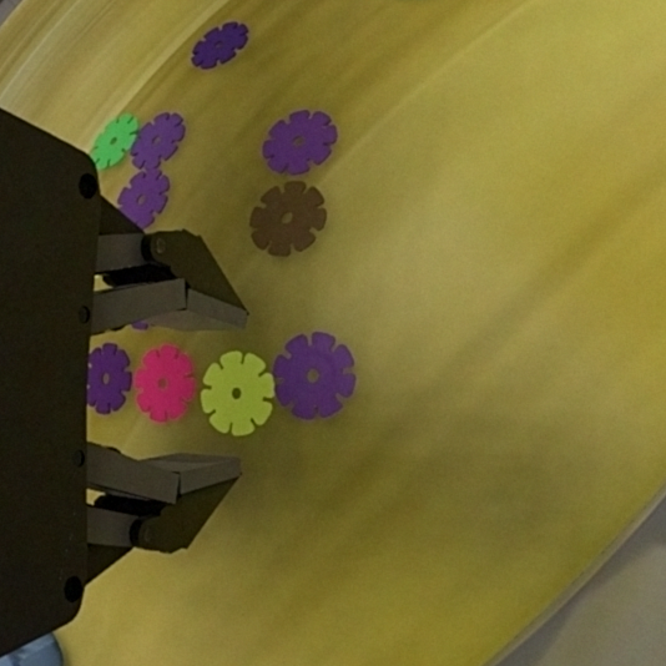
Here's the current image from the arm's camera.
Input: In this image, is the lime snowflake block at column 221, row 420 over 100 mm away from the camera?
A) No
B) Yes
Output: B)
Input: what's the real distance the brown snowflake block at column 298, row 202 to the lime snowflake block at column 221, row 420
A) 58 mm
B) 91 mm
C) 37 mm
Output: B)
Input: How much distance lies between the surface at column 212, row 494 and the surface at column 36, row 400, point to point?
A) 20 mm
B) 85 mm
C) 41 mm
Output: B)
Input: Where along the depth axis is the pink snowflake block at column 173, row 388, counting from the camera?
A) 109 mm
B) 34 mm
C) 61 mm
D) 194 mm
Output: D)
Input: Depth of the surface at column 326, row 344 from the viewer?
A) 177 mm
B) 83 mm
C) 121 mm
Output: A)
